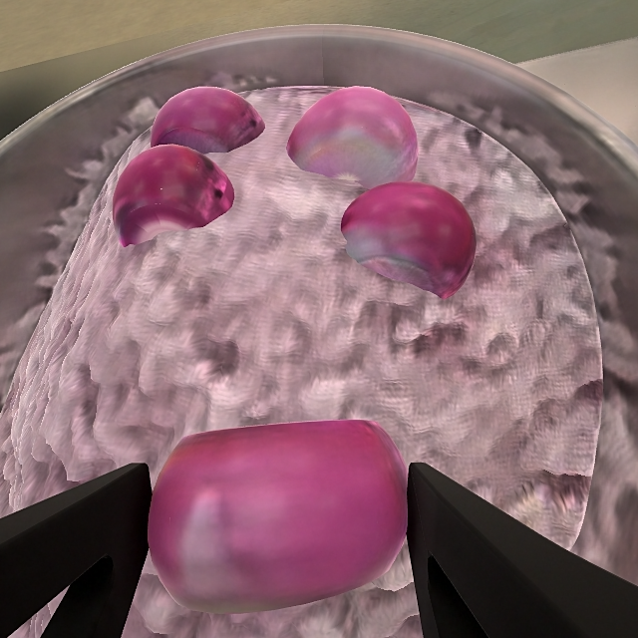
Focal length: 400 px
Question: Camera distance of the onion @ column 269, row 544?
[a] 2.3 in
[b] 10.9 in
[c] 1.0 in
[d] 5.0 in
Answer: [a]

Question: What's the camera depth reading for pixel column 608, row 535?
[a] 2.2 in
[b] 4.8 in
Answer: [b]

Question: Distance from pixel column 346, row 392 to the onion @ column 269, row 544?
[a] 0.3 in
[b] 0.6 in
[c] 1.2 in
[d] 2.3 in
Answer: [d]

Question: in the picture how much farther away pixel column 346, row 392 is than pixel column 299, row 496
[a] 1.1 in
[b] 0.6 in
[c] 2.0 in
[d] 3.8 in
Answer: [c]

Question: what is distance of pixel column 433, row 380 to the camera
[a] 1.0 in
[b] 2.2 in
[c] 0.5 in
[d] 4.8 in
Answer: [d]

